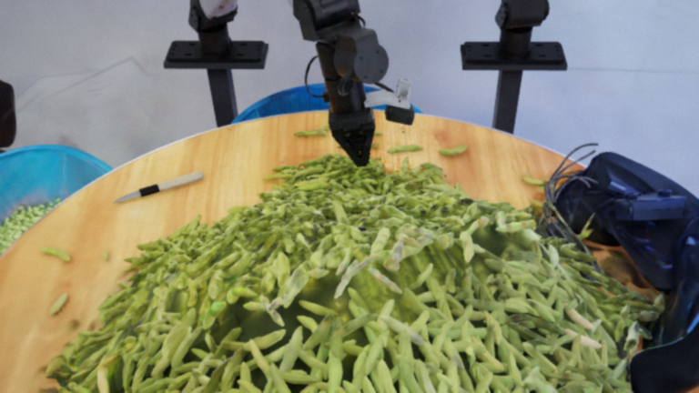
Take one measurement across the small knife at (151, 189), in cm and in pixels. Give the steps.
Real span: about 15.5 cm
Opposite edges: (114, 201), (203, 174)
Span in pixels = sqrt((203 - 114)^2 + (201 - 174)^2) = 93 px
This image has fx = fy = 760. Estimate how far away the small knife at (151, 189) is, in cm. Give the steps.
Distance = focal length * real span / span in pixels = 760 * 15.5 / 93 = 126.7 cm
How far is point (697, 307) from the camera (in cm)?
97.6
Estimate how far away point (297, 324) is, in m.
0.808
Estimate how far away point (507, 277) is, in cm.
90.2
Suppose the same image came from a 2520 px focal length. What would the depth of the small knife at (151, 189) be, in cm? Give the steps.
Distance = focal length * real span / span in pixels = 2520 * 15.5 / 93 = 420.0 cm
